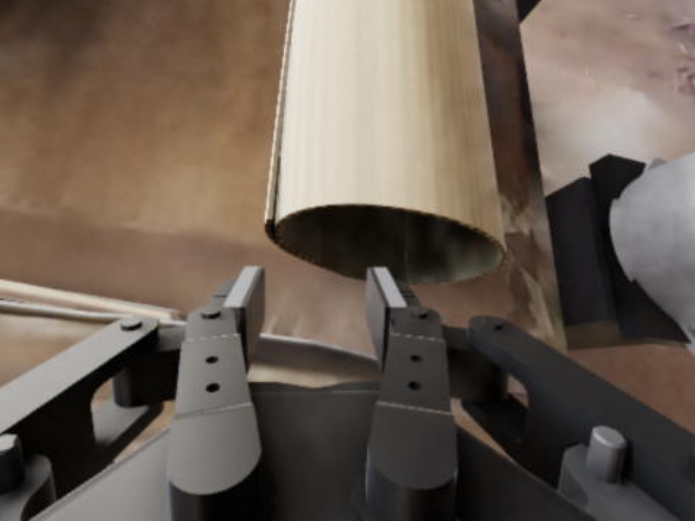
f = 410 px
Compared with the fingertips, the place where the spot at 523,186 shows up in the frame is higher.
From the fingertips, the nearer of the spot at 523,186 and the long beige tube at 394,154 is the long beige tube.
